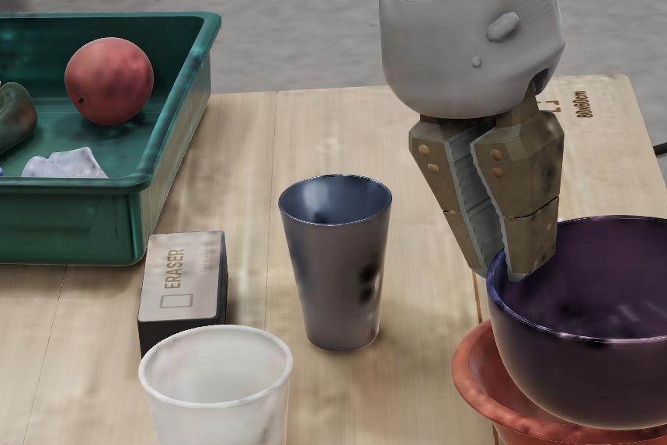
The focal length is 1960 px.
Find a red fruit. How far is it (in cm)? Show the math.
Position in the image: (119, 84)
Edge pixels: (73, 104), (146, 55)
Apparent span = √((146 - 73)² + (104 - 55)²) = 88 px
True span ≈ 7.4 cm
Depth = focal length × true span / apparent span = 1960 × 7.4 / 88 = 164.8 cm
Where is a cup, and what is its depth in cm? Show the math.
Position in the image: (347, 304)
Edge pixels: (319, 348), (337, 174)
Apparent span = √((337 - 319)² + (348 - 174)²) = 175 px
True span ≈ 11.8 cm
Depth = focal length × true span / apparent span = 1960 × 11.8 / 175 = 132.2 cm
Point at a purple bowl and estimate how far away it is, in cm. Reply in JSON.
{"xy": [631, 312], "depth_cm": 111.3}
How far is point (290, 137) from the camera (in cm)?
161.6
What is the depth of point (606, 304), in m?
1.115
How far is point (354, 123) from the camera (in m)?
1.633
